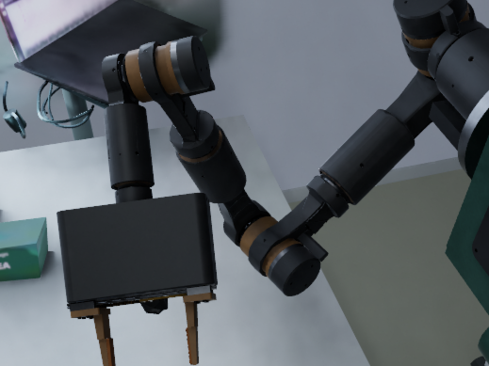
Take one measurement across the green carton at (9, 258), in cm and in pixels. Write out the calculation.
Physical size ≈ 9.6 cm
Edge pixels: (6, 222), (12, 280)
Size in pixels = √((12 - 6)² + (280 - 222)²) = 58 px
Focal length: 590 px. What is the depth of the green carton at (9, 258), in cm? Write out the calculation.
Depth = focal length × physical size / size in pixels = 590 × 9.6 / 58 = 97.7 cm
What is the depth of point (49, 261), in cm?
100.2
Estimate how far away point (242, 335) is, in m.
0.921
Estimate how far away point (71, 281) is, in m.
0.544
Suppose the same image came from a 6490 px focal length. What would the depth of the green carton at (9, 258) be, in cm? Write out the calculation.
Depth = focal length × physical size / size in pixels = 6490 × 9.6 / 58 = 1074.2 cm
